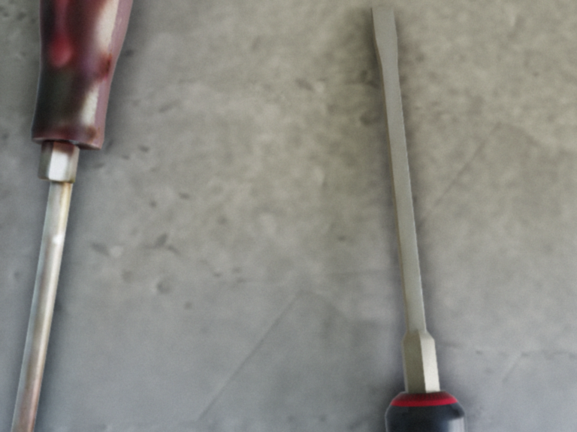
need distance the long screwdriver at [79, 121] to the surface at [149, 241]
Answer:
0.048 m.
What distance is the long screwdriver at [79, 121] from the camera at?
Answer:
0.199 m.
how far is the surface at [481, 336] from the surface at [129, 301] in real life
Answer:
0.124 m.
How far from the surface at [363, 295] is the surface at [180, 306]?
Answer:
0.064 m.
Where along the depth axis is the surface at [481, 336], counting from the camera?
Answer:
0.209 m.
What's the camera depth reading for the surface at [383, 430]?
Answer:
0.205 m.
